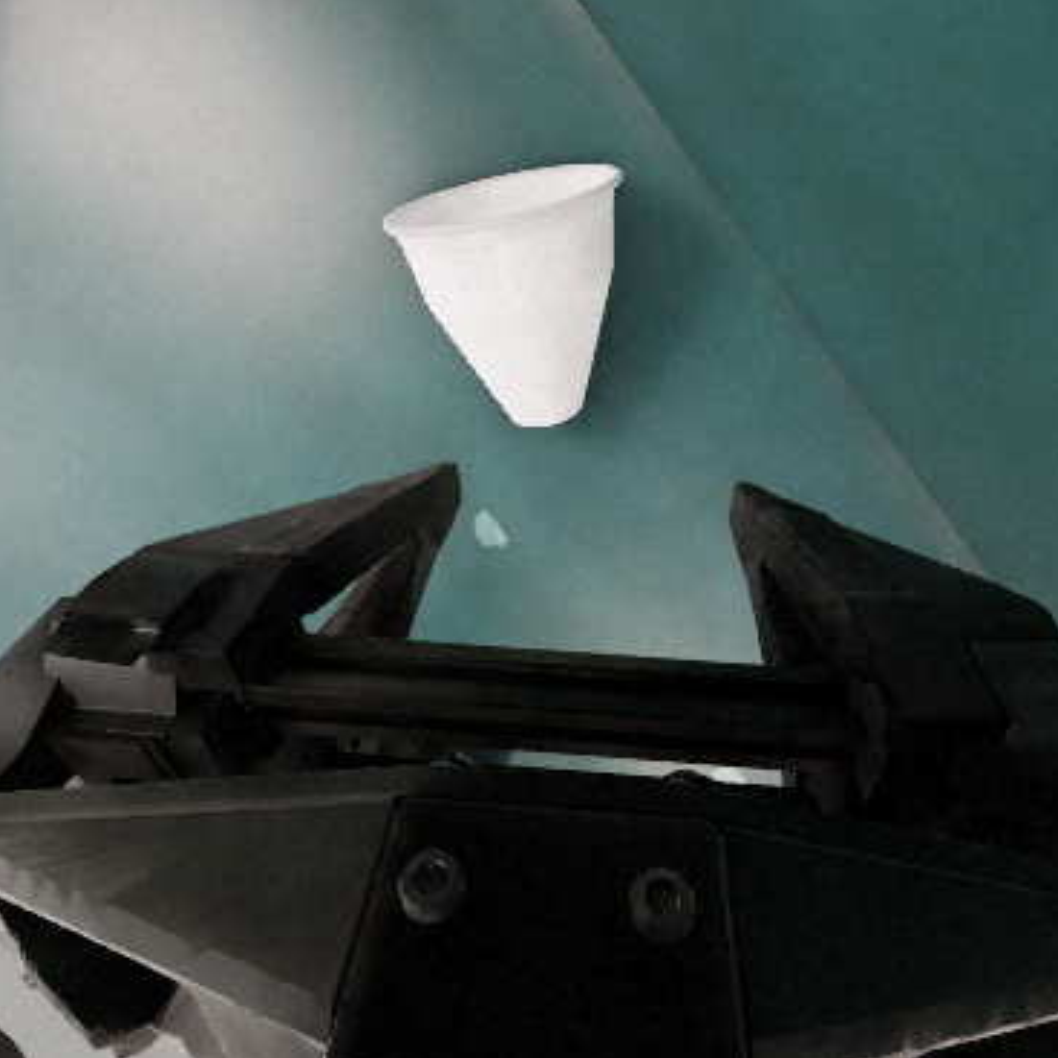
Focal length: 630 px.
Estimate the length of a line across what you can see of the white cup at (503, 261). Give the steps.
Physical size ≈ 8.7 cm
Edge pixels: (503, 175), (503, 405)
Apparent size = 405 - 175 = 230 px
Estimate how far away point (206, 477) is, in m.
0.308
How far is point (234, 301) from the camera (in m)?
0.273
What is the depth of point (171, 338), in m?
0.283
